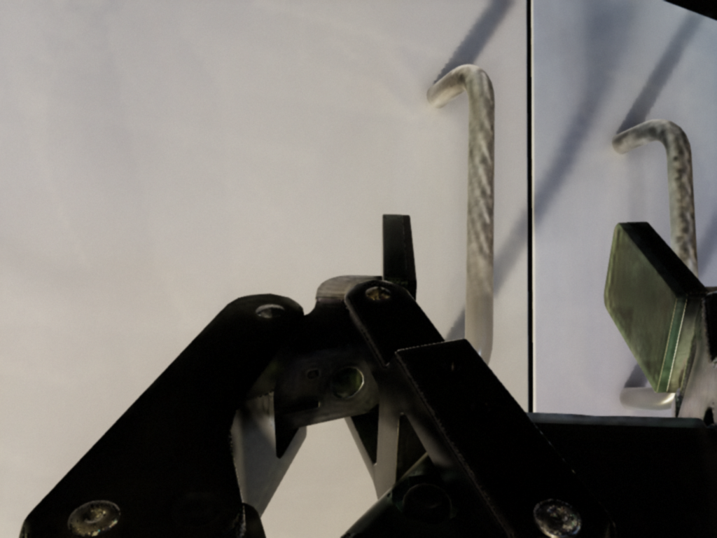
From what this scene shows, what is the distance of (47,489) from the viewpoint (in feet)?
0.573

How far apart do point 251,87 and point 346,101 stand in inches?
1.26

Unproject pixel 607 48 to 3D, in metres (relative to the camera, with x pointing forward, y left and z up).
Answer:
(0.285, -0.102, 0.090)

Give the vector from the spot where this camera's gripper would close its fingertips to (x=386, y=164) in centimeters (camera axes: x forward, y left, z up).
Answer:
(6.4, 2.6, 3.1)

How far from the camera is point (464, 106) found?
249mm

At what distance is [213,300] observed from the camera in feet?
0.657

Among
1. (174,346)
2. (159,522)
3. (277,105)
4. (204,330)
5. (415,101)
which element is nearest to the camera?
(159,522)

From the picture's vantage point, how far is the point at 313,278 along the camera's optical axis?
0.214 m

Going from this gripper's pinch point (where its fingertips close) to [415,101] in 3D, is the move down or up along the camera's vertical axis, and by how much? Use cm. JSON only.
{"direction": "up", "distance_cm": 5.4}

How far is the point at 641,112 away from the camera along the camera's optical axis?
287 mm

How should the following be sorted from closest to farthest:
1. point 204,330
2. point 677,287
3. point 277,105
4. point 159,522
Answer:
point 159,522
point 204,330
point 677,287
point 277,105

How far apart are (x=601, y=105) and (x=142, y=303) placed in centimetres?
19.4

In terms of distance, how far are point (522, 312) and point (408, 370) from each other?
16.0 cm

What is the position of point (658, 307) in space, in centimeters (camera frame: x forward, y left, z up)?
(13.6, -5.9, -0.7)

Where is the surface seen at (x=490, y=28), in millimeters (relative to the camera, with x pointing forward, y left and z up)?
(261, -50, 90)

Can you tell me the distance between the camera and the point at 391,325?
0.366 feet

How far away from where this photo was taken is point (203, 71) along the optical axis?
21.1 centimetres

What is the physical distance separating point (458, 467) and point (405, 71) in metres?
0.186

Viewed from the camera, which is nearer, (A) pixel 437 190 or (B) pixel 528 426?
(B) pixel 528 426

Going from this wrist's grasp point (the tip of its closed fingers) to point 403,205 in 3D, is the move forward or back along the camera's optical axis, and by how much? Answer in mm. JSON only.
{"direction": "forward", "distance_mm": 64}

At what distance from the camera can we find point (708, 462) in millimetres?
88

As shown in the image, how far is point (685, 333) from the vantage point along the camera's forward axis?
0.430ft

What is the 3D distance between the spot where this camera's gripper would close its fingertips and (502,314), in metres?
0.077

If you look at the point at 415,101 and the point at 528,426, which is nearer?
the point at 528,426

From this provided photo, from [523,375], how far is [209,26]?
154 millimetres

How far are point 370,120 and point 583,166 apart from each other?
0.299 feet

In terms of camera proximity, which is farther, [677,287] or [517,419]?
[677,287]
